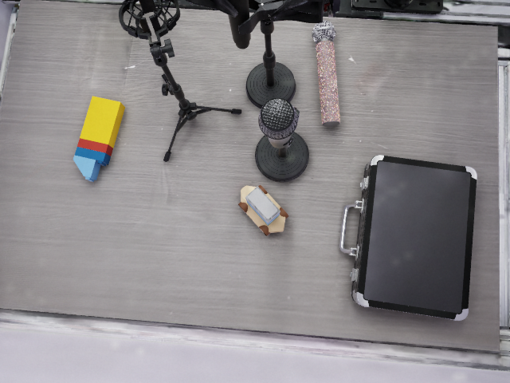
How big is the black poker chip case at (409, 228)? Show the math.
True span ≈ 29.4 cm
Edges: (399, 311), (419, 160)
Span in the image = √((419 - 399)² + (311 - 160)²) = 152 px
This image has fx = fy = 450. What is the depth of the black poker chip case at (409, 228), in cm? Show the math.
Depth = focal length · true span / span in the image = 450 · 29.4 / 152 = 87.0 cm
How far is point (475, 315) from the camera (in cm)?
90.2
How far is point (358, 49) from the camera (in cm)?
100.6
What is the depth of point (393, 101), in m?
0.983
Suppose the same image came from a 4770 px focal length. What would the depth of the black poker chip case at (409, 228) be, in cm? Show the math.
Depth = focal length · true span / span in the image = 4770 · 29.4 / 152 = 922.6 cm
